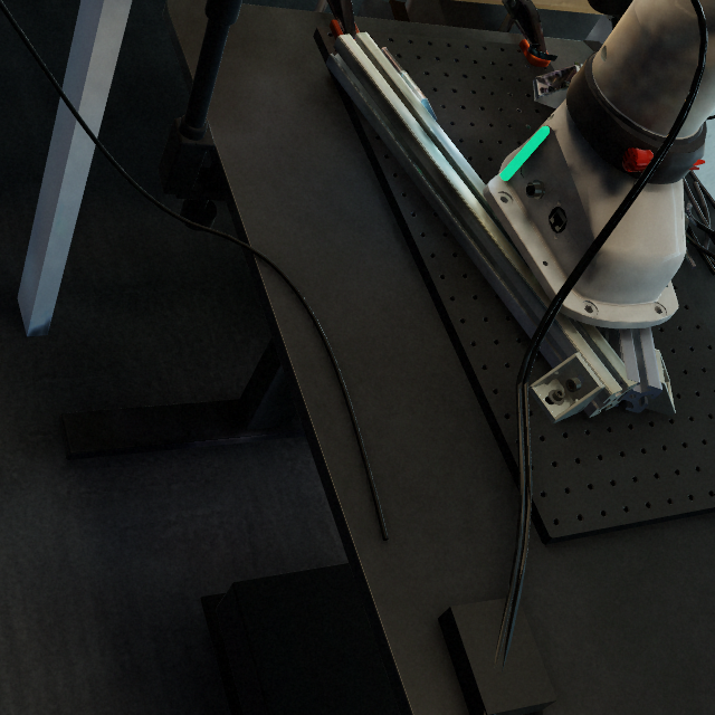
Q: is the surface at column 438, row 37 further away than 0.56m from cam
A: Yep
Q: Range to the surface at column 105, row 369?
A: ~1.70m
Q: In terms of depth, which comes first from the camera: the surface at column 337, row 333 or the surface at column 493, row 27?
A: The surface at column 337, row 333
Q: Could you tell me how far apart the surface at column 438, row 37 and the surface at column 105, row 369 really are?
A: ~0.78m
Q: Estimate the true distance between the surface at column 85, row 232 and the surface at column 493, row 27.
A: ~0.83m
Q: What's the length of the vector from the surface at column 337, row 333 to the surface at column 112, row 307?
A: ~0.94m
